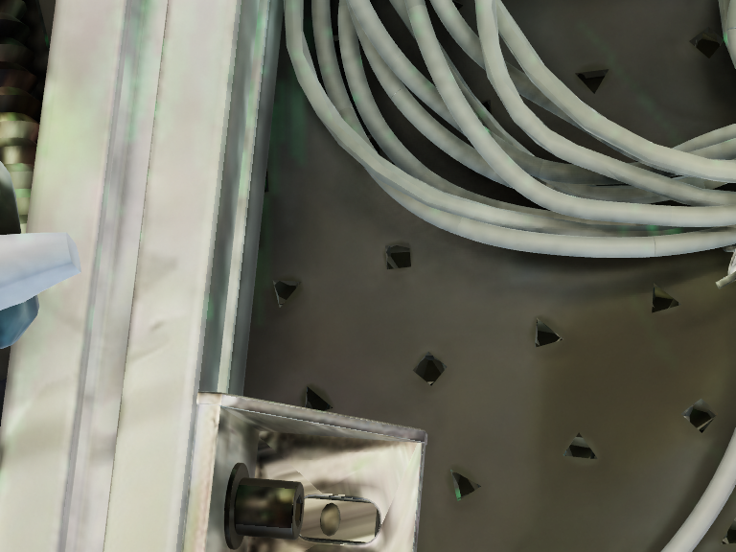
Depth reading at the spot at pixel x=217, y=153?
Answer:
Estimated at 37.7 cm.
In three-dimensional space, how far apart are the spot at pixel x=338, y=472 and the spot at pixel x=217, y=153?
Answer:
Estimated: 7.2 cm.
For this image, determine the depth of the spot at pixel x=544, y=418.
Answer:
Maybe 39.6 cm.
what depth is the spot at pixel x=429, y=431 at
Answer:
It's about 39.9 cm away.
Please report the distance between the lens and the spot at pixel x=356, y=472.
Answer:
It's roughly 39.5 cm from the lens.
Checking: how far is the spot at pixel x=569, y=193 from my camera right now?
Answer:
I'd say 39.7 cm.
